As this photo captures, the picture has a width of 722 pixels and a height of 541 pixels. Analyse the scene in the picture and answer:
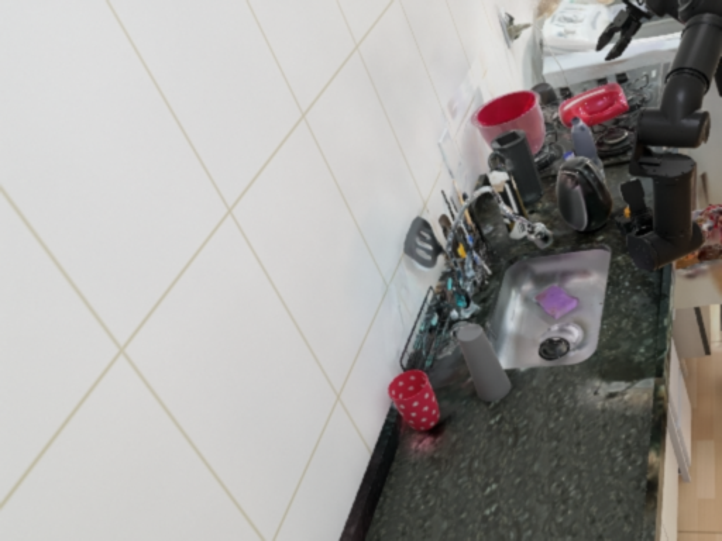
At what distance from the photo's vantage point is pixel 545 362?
1.904 m

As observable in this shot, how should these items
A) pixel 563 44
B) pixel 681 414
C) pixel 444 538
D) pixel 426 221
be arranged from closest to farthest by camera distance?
pixel 444 538
pixel 426 221
pixel 681 414
pixel 563 44

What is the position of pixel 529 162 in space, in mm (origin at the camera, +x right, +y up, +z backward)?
(483, 309, -2232)

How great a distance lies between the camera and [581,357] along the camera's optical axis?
186.8 cm

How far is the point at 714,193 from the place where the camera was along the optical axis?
3.102 meters

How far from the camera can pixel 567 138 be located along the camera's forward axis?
251.5cm

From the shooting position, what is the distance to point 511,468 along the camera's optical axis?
1.527m

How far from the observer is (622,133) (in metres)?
2.336

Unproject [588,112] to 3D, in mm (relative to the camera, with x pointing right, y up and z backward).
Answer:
(706, 492, -2414)

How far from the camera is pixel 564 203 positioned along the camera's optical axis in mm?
1997

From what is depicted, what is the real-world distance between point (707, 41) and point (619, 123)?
81.5cm

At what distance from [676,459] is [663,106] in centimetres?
127.8

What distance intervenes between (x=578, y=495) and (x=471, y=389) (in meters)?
0.395

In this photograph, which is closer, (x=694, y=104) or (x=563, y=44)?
(x=694, y=104)

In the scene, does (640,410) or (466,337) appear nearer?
(640,410)

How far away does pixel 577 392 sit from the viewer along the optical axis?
5.306 ft

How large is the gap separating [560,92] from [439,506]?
1.760 meters
